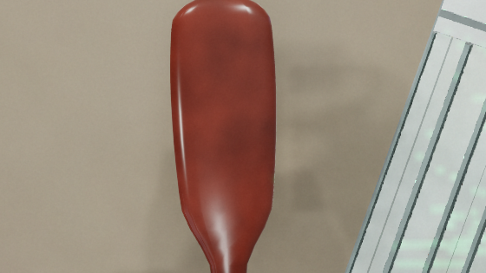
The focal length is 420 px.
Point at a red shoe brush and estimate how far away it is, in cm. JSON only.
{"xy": [219, 88], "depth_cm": 13.5}
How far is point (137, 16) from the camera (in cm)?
21.1
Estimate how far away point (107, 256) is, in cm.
21.6
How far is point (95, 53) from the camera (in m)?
0.212
